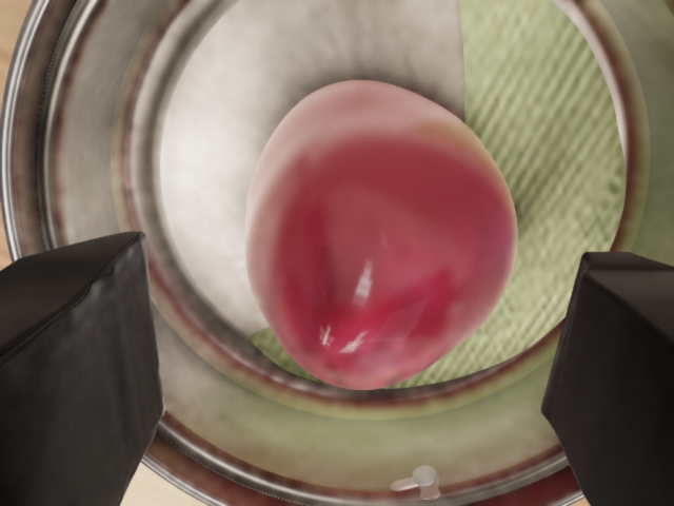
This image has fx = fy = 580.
Q: What's the range from the camera to the spot at pixel <492, 189> (m)? No need to be exact.
A: 0.07 m.
Q: Is the spot at pixel <522, 33> less than 0.21 m away from where the picture was taken?
A: Yes.
Q: Depth reading at the spot at pixel <102, 189> (m)? No need to be exact.
A: 0.09 m.
Q: The spot at pixel <451, 335> closer than 0.13 m to the lens?
A: Yes.
Q: What is the true 3D distance from the spot at pixel <544, 12> to the spot at pixel <490, 228> (m)? No need to be exact.
A: 0.04 m.
